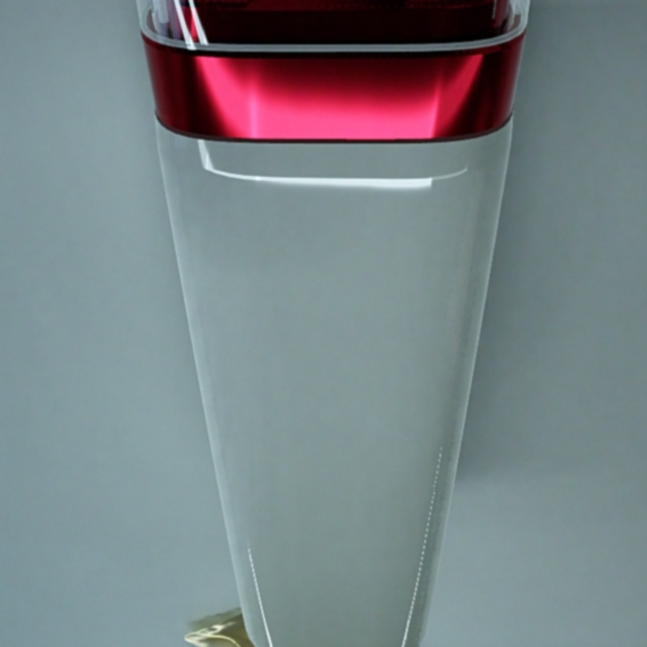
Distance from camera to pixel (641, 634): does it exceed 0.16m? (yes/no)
yes

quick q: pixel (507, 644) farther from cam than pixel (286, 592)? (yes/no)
yes

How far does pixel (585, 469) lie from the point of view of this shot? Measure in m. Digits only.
0.162

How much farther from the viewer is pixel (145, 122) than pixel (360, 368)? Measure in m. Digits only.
0.022

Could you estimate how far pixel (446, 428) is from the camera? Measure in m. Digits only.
0.096

